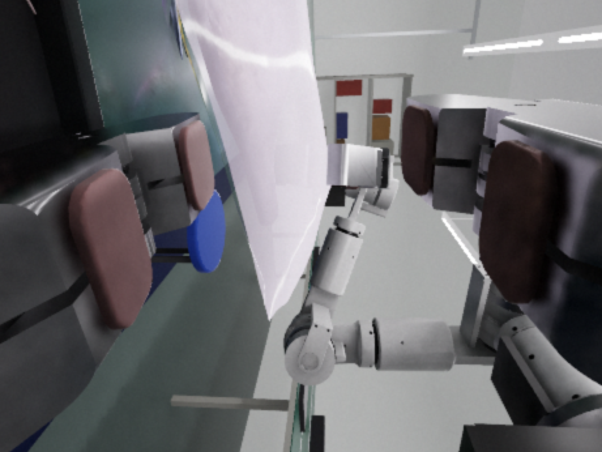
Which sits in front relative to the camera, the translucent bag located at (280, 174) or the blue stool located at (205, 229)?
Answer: The translucent bag
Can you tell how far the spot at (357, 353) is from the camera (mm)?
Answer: 652 mm
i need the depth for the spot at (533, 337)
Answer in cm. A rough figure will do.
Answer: 51 cm
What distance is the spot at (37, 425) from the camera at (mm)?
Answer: 56 mm
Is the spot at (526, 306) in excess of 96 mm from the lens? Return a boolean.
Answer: False
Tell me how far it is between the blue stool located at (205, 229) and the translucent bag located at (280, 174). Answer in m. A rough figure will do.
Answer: 1.10 m
